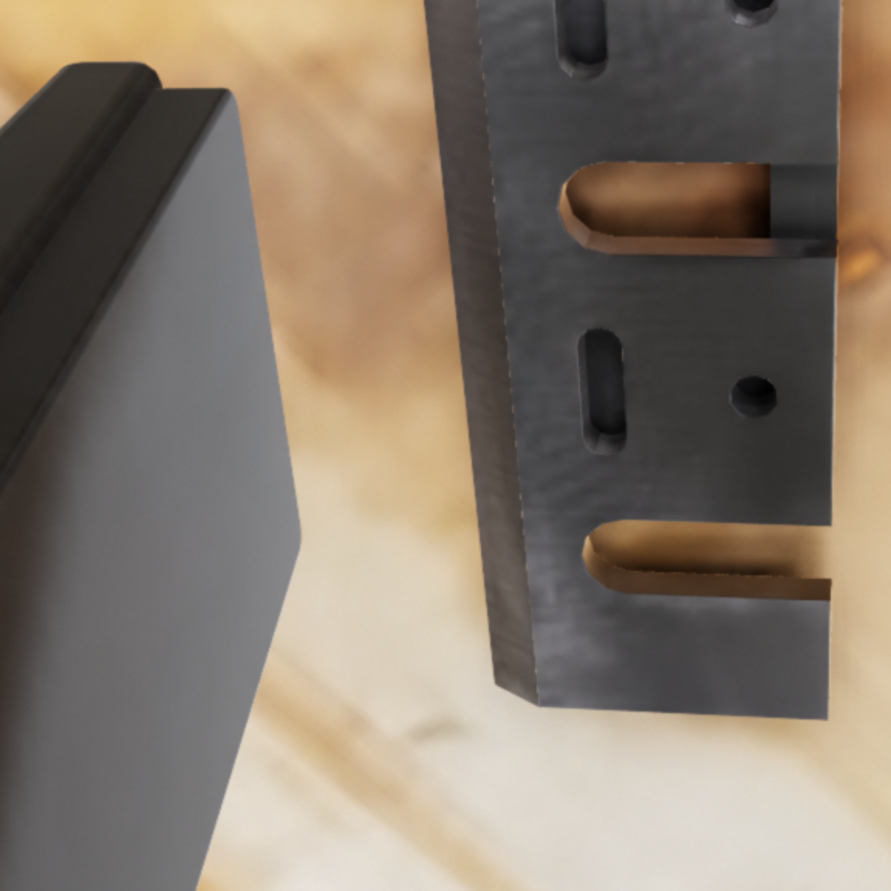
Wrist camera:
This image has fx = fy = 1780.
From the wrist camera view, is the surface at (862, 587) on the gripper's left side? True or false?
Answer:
False.
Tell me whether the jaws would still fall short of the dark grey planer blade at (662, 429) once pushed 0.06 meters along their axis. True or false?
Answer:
False.
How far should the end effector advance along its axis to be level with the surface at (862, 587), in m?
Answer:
0.044 meters.
